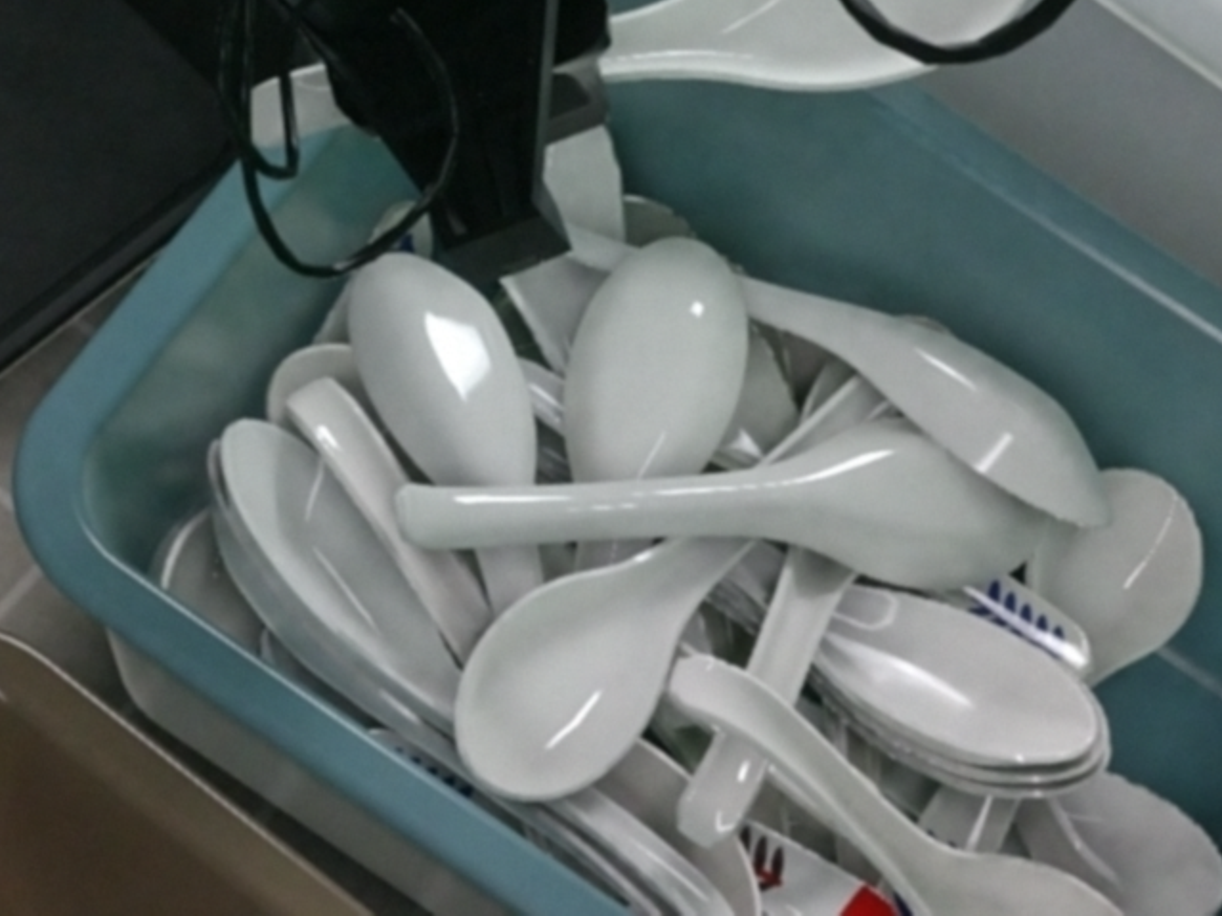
Estimate the physical length of the spoon located at (945, 377) from the picture.
0.083 metres
Compute the depth of the white spoon located at (591, 691) in camera coordinates.
0.937 metres
